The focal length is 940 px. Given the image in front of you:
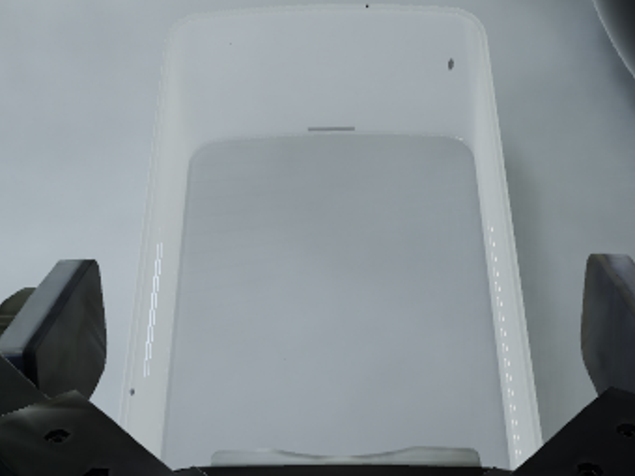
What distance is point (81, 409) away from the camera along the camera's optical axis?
0.108 m

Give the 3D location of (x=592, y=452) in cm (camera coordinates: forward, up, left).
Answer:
(9.8, -2.2, -2.8)

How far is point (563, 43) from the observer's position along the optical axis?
29.5cm

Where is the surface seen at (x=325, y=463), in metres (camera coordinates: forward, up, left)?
(0.109, -0.025, -0.001)

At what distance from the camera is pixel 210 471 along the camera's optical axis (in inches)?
4.25

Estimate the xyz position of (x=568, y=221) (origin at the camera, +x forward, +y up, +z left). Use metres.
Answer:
(0.262, 0.005, -0.070)

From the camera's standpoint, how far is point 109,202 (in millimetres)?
271

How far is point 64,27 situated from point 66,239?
0.082m

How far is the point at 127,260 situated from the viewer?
26.1 cm

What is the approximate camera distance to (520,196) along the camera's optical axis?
0.266 m

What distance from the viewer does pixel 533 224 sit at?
0.262 meters

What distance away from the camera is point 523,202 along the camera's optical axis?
0.265m

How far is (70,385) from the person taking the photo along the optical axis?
15.1 cm
